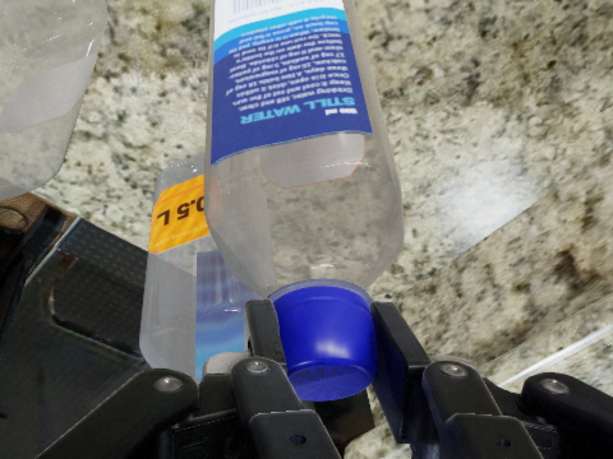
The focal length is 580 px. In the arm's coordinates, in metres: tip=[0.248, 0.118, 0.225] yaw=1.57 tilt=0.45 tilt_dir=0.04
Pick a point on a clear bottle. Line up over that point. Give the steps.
Clear bottle: at (291, 66)
Going straight down, the gripper lands at: (270, 70)
Gap right in the picture ≈ -0.004 m
Gap up in the picture ≈ 0.047 m
Picture right, in the arm's axes = (cos(yaw), sin(yaw)) = (cos(1.57), sin(1.57)) = (0.001, 1.000)
Picture up, in the arm's axes = (-sin(yaw), cos(yaw)) = (-1.000, 0.001)
Move = gap right × picture right + gap up × picture up = -0.004 × (0.001, 1.000) + 0.047 × (-1.000, 0.001) = (-0.047, -0.004) m
New position = tip + move = (0.248, 0.118) + (-0.047, -0.004) = (0.201, 0.114) m
Length of the move = √((-0.047)² + (-0.004)²) = 0.047 m
Lined up before moving (within 0.02 m)? 0.047 ≥ 0.02, so no
